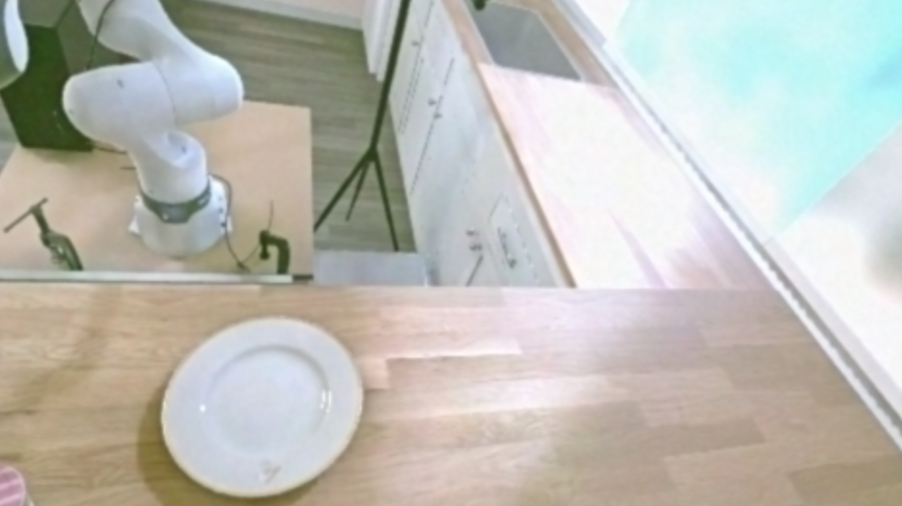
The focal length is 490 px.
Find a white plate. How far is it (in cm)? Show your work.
Pixel: (258, 437)
Opposite edges: (261, 317), (261, 495)
Size in pixels = 495 - 317 = 178 px
Real size ≈ 25.1 cm
Depth = focal length · real size / size in pixels = 490 · 25.1 / 178 = 69.1 cm
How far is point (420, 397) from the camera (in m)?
0.775
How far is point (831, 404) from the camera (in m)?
1.031
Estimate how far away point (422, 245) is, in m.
2.101
